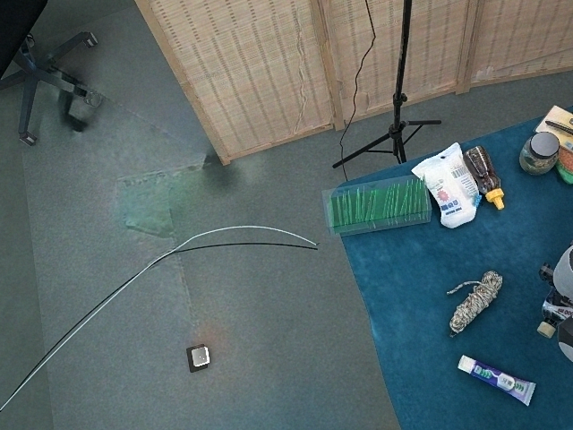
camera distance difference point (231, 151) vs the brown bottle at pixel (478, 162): 1.0 m.
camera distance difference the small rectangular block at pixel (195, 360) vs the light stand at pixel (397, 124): 0.3 m.
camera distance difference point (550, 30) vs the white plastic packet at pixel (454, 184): 0.6 m.
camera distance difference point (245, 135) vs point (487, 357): 1.0 m.
